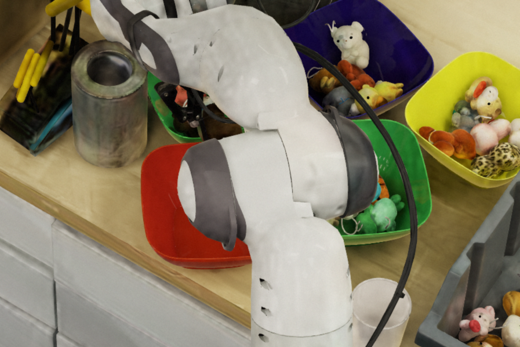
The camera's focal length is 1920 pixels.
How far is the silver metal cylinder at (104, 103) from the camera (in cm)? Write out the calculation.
Actual size ≈ 10.4 cm
Endpoints: (72, 103), (147, 103)
Size in the image = 147 − 72 = 75 px
Distance = focal length × actual size / size in the image = 1920 × 10.4 / 75 = 266.2 cm
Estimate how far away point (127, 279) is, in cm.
270.1
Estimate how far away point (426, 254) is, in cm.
265.6
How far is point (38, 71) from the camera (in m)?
2.648
